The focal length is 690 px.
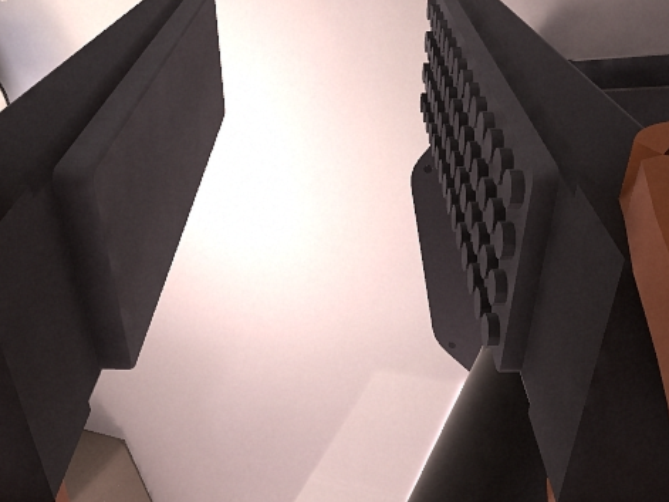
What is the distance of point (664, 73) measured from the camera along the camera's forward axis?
3.031ft

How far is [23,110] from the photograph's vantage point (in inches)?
2.35

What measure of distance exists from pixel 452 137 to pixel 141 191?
0.039 m

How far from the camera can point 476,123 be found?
68mm

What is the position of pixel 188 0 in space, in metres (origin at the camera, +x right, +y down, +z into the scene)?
(-0.020, -0.035, 0.096)

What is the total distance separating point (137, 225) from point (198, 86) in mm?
34

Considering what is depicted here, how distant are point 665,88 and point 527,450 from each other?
457mm

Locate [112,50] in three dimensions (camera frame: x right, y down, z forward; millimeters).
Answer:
(-24, -21, 74)

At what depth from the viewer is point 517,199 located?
5.4cm

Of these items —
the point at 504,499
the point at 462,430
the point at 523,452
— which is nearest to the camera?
the point at 504,499

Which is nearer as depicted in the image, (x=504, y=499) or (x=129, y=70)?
(x=129, y=70)

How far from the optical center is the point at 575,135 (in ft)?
0.179

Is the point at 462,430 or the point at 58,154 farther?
the point at 462,430

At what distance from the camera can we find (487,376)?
0.711 meters

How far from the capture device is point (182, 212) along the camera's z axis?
8.2 cm

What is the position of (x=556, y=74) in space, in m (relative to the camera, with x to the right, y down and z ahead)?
(0.021, -0.017, 0.067)

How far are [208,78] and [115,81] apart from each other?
33 mm

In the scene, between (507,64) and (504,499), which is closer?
(507,64)

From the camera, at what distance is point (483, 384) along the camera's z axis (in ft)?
2.301

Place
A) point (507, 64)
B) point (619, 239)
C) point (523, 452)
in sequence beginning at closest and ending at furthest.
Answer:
point (619, 239)
point (507, 64)
point (523, 452)

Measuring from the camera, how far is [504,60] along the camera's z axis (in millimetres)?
71

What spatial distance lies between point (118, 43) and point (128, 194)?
0.079ft
